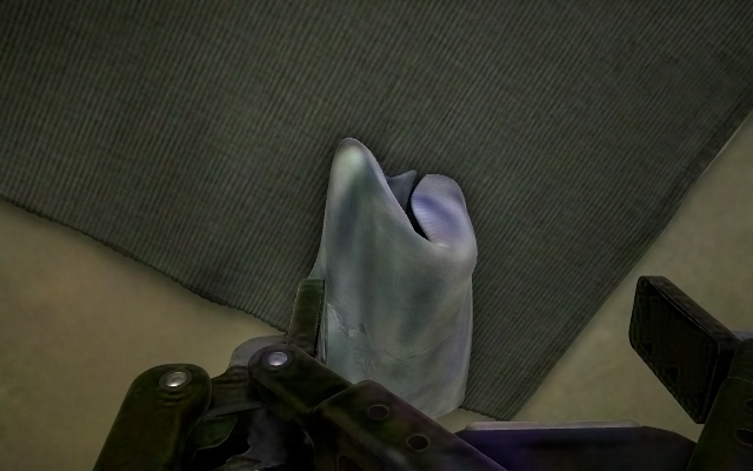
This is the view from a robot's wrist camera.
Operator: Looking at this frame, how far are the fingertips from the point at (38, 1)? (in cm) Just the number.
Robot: 25.0
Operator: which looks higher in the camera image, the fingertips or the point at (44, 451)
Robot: the fingertips
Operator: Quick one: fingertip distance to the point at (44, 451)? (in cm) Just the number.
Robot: 33.8
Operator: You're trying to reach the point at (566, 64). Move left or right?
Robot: right
